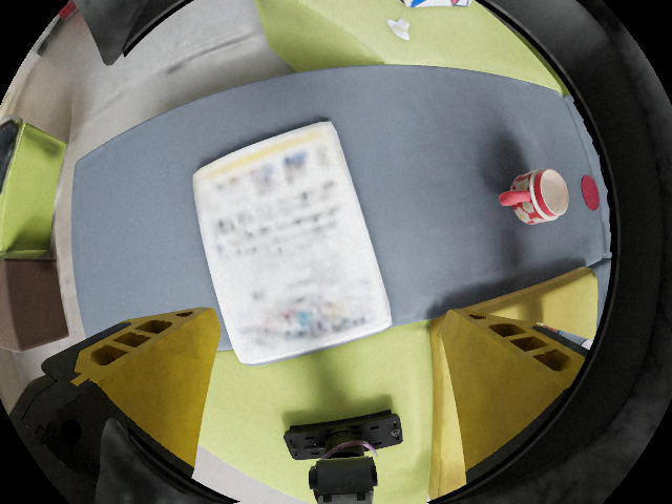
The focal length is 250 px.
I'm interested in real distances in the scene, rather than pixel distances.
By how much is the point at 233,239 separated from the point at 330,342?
21.3cm

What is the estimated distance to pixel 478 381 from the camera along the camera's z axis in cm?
6.6

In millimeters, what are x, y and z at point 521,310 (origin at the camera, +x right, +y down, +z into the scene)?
(309, 97, 335)

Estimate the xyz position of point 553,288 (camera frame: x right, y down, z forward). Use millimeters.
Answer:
(403, 67, 342)

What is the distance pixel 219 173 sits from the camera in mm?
361

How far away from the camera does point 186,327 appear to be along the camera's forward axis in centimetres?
7.2

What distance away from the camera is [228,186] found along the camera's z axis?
0.36 m

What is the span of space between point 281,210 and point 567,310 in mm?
558

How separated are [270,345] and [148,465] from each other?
0.38 meters

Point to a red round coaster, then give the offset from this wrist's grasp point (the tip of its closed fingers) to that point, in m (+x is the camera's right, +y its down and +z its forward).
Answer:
(590, 196), offset (0.624, -0.163, 0.285)

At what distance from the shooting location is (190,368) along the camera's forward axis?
2.81 inches

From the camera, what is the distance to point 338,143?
364mm

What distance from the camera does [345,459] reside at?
0.25 m

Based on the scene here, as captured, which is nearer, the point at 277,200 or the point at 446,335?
the point at 446,335

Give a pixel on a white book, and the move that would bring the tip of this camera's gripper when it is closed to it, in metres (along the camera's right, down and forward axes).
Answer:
(293, 290), offset (-0.060, 0.028, 0.265)

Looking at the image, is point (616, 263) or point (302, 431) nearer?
point (616, 263)

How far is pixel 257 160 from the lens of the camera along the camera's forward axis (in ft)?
1.19

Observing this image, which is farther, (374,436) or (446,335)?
(374,436)

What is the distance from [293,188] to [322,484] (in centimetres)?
40.4
